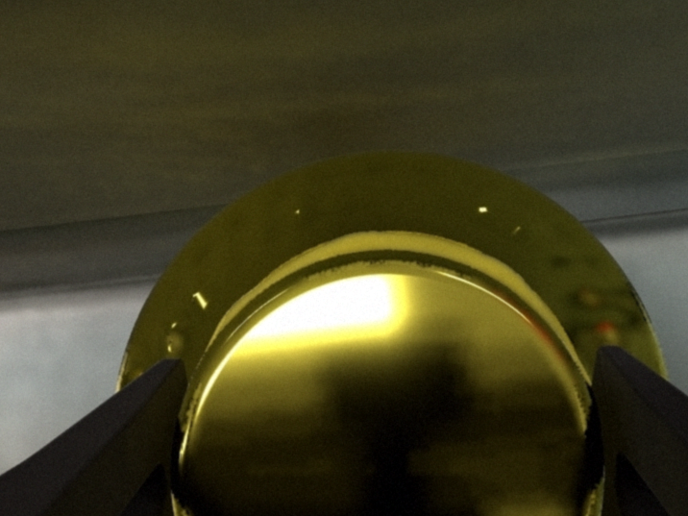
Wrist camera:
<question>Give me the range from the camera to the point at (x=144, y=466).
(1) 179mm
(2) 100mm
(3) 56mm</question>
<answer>2</answer>
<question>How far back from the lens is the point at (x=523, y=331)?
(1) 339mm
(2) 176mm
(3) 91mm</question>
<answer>3</answer>
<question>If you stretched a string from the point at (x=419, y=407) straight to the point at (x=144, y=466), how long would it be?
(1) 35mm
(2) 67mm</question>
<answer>1</answer>
